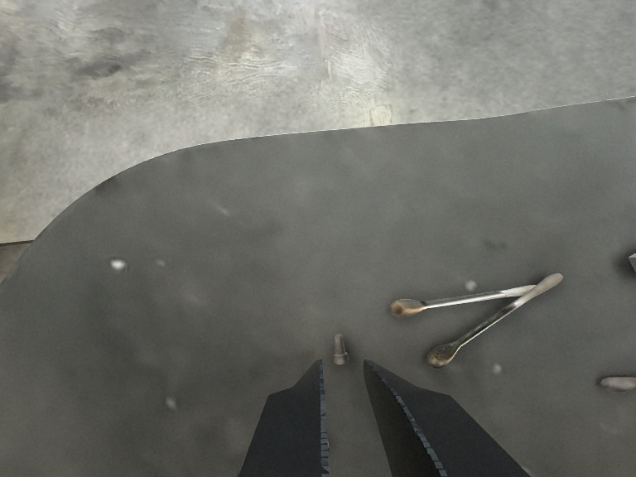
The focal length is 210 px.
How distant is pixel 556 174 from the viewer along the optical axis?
4.23 inches

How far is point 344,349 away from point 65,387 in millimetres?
128

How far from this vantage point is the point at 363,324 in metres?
0.098

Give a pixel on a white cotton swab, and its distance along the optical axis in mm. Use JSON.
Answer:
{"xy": [404, 309], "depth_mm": 93}

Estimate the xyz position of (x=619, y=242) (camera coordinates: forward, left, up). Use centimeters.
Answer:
(10.3, -15.0, -0.2)

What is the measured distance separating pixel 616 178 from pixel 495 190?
63mm

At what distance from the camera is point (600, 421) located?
94 millimetres

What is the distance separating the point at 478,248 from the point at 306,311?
0.294ft

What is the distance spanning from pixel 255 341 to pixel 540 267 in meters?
0.142

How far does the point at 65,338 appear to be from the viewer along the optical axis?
9.7cm

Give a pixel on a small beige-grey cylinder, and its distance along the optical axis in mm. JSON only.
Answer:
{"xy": [340, 349], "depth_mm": 93}

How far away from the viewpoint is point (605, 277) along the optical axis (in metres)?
0.101

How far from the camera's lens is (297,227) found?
0.340 feet

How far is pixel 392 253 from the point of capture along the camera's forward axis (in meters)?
0.102

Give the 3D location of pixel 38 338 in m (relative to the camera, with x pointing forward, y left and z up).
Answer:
(0.097, 0.131, -0.047)

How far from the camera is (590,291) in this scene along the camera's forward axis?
10.0 centimetres
